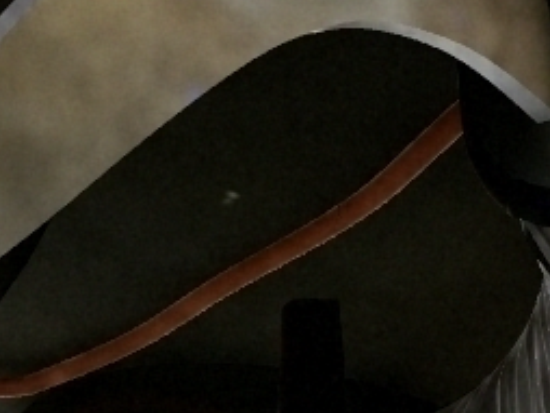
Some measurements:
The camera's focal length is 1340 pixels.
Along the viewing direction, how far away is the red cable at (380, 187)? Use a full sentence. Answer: The distance between the lens and the red cable at (380, 187) is 7.3 inches.
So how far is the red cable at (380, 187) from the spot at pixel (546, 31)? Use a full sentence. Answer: Going straight from the red cable at (380, 187) to the spot at pixel (546, 31) covers 3.5 inches.
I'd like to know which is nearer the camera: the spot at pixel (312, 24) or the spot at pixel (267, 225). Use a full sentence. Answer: Of the spot at pixel (312, 24) and the spot at pixel (267, 225), nearest the camera position is the spot at pixel (312, 24).
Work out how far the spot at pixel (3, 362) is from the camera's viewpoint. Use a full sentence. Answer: Along the camera's viewing axis, the spot at pixel (3, 362) is 10.2 inches out.
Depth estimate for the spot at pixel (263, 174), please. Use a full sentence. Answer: The spot at pixel (263, 174) has a depth from the camera of 7.6 inches.
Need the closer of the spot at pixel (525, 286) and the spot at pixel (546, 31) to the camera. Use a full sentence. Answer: Comparing how far the spot at pixel (525, 286) and the spot at pixel (546, 31) are from the camera, the nearer is the spot at pixel (546, 31).
